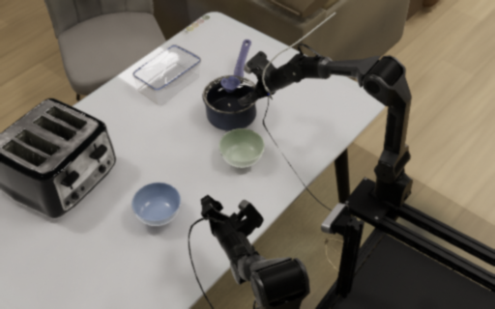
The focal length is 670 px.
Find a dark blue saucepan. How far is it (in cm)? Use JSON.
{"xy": [218, 118], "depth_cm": 200.1}
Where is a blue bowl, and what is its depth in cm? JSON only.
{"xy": [156, 210], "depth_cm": 183.8}
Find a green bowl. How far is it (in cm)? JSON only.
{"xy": [239, 144], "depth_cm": 198.5}
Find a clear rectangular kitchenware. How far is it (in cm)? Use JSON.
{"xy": [174, 71], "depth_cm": 210.9}
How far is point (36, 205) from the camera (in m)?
1.807
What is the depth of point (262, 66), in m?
1.827
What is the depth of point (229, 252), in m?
1.501
